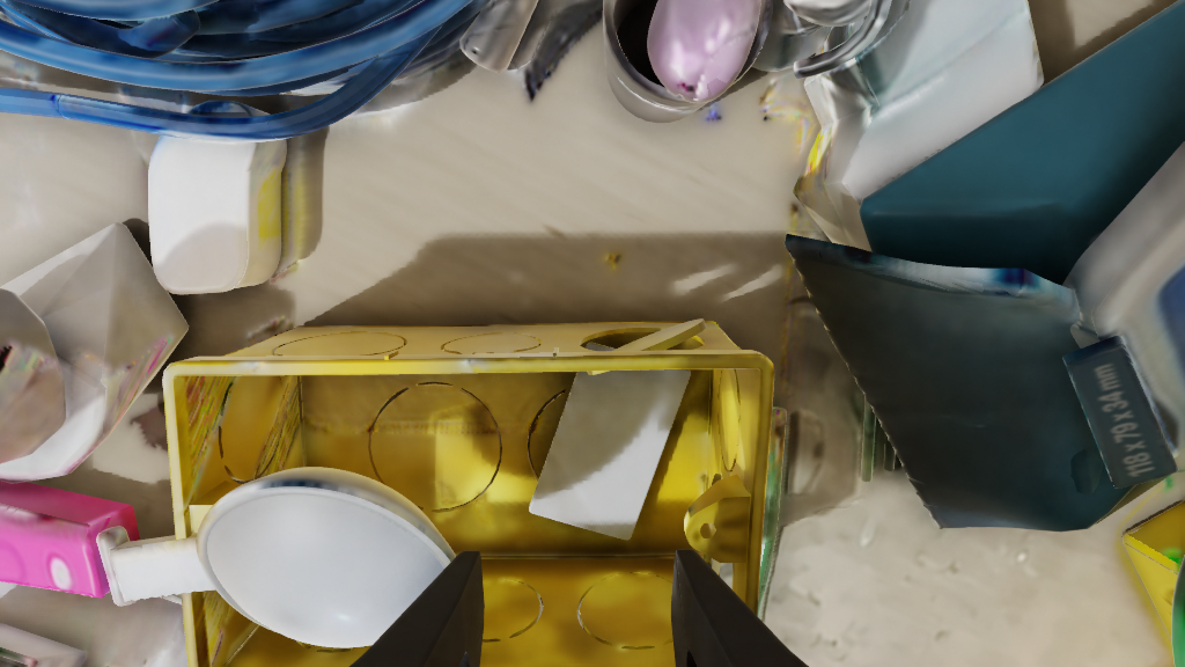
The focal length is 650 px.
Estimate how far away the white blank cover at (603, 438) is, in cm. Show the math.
Actual size ≈ 2.5 cm
Endpoints: (559, 423), (659, 459)
Size in pixels = √((659 - 559)² + (459 - 423)²) = 106 px
Distance from the camera = focal length × actual size / size in pixels = 650 × 2.5 / 106 = 15.3 cm
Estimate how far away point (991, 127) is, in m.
0.12
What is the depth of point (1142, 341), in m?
0.09
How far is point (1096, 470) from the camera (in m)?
0.13
